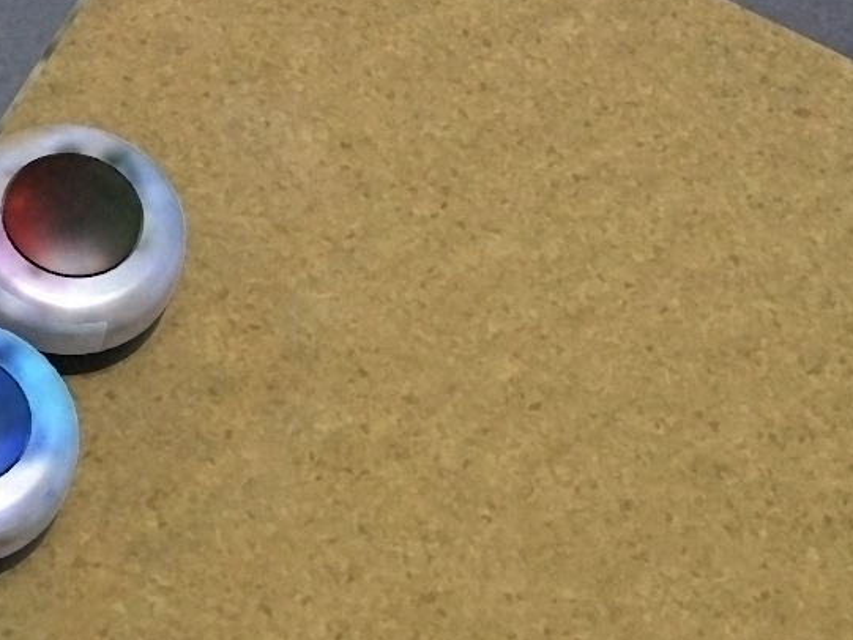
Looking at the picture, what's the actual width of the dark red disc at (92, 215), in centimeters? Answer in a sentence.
A grasp on the dark red disc at (92, 215) requires a jaw opening of about 4.1 cm.
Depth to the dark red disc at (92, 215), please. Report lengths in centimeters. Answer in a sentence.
The estimated depth of the dark red disc at (92, 215) from the camera is 74.2 cm.
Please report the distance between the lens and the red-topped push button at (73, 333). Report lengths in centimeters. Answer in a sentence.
The red-topped push button at (73, 333) lies at roughly 73.3 cm from the camera.
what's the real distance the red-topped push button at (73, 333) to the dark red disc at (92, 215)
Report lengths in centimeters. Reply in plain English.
Straight-line distance, the red-topped push button at (73, 333) to the dark red disc at (92, 215): 3.6 cm.
